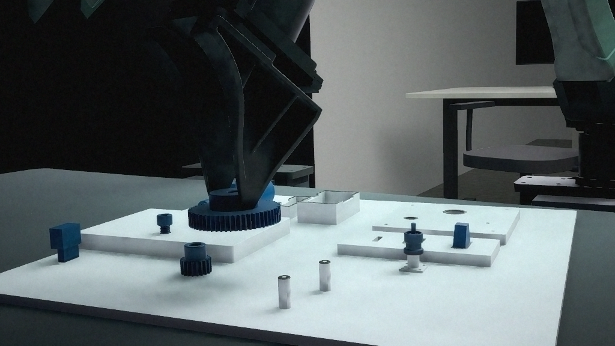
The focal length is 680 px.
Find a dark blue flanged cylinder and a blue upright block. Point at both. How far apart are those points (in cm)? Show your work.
Dark blue flanged cylinder: at (413, 245), depth ≈ 47.5 cm
Blue upright block: at (462, 236), depth ≈ 50.3 cm
Gap in the image plane ≈ 4.1 cm
Depth gap = 50.3 - 47.5 = 2.8 cm
Total distance = sqrt(gap in the image plane^2 + depth gap^2) = sqrt(4.1^2 + 2.8^2) = 5.0 cm
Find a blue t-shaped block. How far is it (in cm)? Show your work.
Location: (62, 233)
Opposite edges: (64, 223), (67, 261)
Size in the image = sqrt((67 - 64)^2 + (261 - 223)^2) = 38 px
True size ≈ 3.0 cm
Depth = focal length * true size / size in the image = 680 * 3.0 / 38 = 53.7 cm
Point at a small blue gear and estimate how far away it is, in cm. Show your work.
Location: (193, 257)
Opposite edges: (196, 242), (196, 276)
Size in the image = 276 - 242 = 34 px
True size ≈ 2.5 cm
Depth = focal length * true size / size in the image = 680 * 2.5 / 34 = 50.0 cm
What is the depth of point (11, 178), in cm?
103.5
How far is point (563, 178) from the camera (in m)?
0.836
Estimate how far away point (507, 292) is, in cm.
42.8
